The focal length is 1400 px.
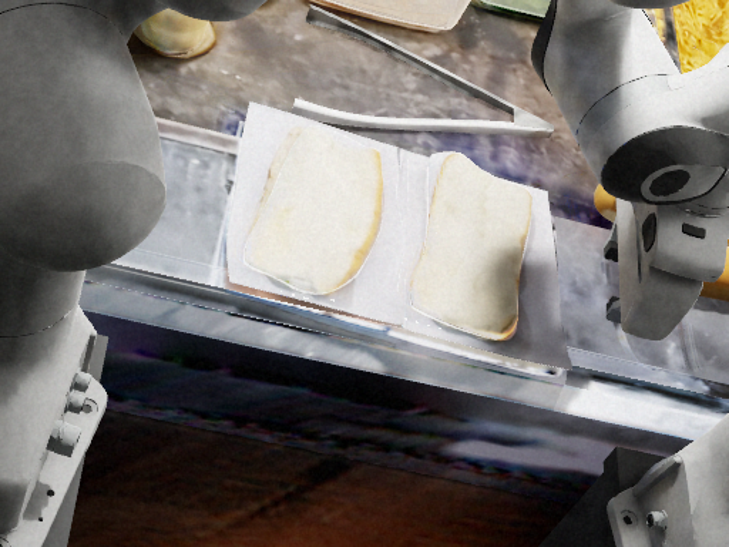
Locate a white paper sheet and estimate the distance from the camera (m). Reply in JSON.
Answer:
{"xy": [261, 165], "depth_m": 1.271}

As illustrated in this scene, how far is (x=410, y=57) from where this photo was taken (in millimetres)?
1455

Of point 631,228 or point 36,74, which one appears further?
point 631,228

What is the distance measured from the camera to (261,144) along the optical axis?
128.8 centimetres

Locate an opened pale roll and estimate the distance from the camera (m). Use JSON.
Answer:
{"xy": [305, 224], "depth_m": 1.227}

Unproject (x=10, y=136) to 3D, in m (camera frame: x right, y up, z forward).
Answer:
(-0.184, 0.072, 0.732)

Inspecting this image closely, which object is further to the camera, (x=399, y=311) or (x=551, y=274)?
(x=551, y=274)

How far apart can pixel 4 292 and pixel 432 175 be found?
0.522 metres

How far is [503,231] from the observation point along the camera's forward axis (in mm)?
1296

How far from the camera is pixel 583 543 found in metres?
1.265

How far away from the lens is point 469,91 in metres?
1.458

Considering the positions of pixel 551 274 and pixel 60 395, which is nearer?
pixel 60 395

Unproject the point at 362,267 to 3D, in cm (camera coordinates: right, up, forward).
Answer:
(-0.2, 0.6, 124.1)

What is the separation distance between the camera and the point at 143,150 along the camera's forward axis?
0.751 meters

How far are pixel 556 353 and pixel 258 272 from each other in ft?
0.887

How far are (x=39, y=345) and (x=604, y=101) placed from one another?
0.459 meters

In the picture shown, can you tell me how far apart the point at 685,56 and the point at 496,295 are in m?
0.570

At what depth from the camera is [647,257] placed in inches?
45.39

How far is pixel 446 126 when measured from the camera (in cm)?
140.2
